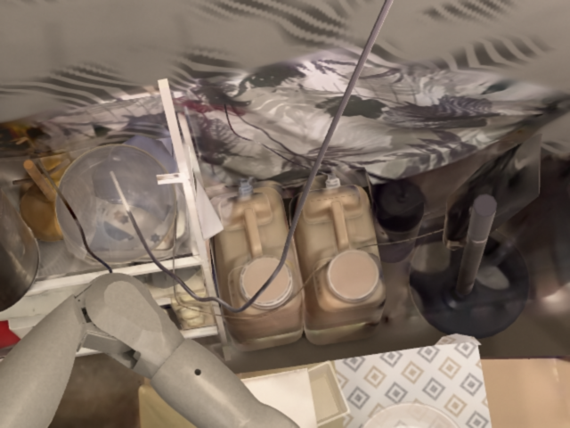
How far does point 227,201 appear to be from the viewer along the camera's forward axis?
259.0 centimetres

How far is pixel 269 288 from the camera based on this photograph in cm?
251.5

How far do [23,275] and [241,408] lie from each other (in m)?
0.73

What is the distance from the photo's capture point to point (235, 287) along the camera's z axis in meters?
2.55

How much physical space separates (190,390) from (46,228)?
79.1 centimetres

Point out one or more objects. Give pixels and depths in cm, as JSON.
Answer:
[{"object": "hanging hose", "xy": [133, 221], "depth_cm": 189.2}]

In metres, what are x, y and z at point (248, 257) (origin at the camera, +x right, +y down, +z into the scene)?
(-0.088, 0.103, 2.604)

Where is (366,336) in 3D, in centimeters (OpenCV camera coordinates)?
(21.4, 32.1, 287.2)

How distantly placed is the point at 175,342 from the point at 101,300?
5.27 inches

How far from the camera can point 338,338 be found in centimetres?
283.6

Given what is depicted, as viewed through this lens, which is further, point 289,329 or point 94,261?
point 289,329

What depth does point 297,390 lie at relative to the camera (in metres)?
2.03

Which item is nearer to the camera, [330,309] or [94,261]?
[94,261]

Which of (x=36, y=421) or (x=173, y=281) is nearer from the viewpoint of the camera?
(x=36, y=421)

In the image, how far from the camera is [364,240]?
2.62 metres

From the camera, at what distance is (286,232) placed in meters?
2.64

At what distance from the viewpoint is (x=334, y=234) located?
2622 mm

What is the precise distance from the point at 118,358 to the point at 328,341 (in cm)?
117.9
